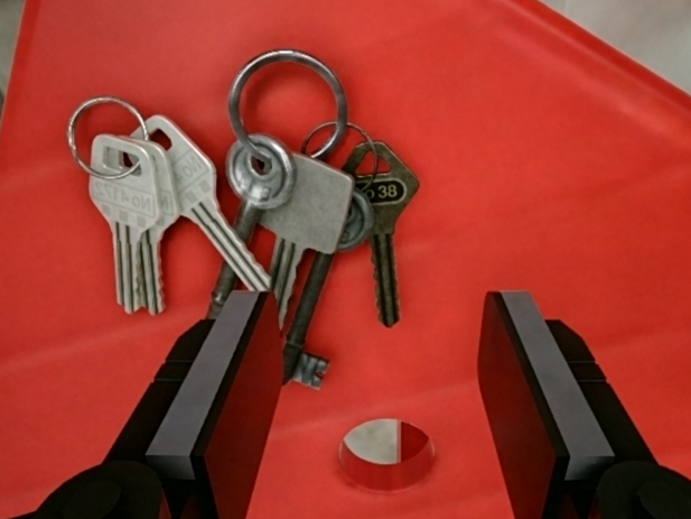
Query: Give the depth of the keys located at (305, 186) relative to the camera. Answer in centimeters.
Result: 12 cm
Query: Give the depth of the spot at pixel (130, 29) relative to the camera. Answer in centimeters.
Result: 12 cm
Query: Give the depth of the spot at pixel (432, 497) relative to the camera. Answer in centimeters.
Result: 17 cm
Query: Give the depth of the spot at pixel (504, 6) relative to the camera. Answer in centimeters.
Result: 11 cm
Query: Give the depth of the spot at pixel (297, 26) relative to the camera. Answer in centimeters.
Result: 11 cm
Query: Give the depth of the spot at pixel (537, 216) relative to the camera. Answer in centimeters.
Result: 13 cm
